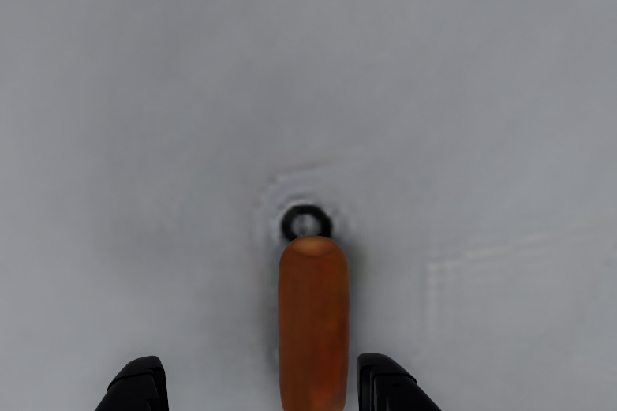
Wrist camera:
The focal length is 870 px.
(1) Is the target, point (x=522, y=368), left or right of where the fingers are?
Solution: The answer is right.
(2) Gripper needs to go left or right to reach point (x=44, y=285)?
Solution: Confirmed: left.
(3) How far does the hand need to go straight ahead to be even with point (x=44, y=285)? No need to be exact.
Solution: 2cm or so.
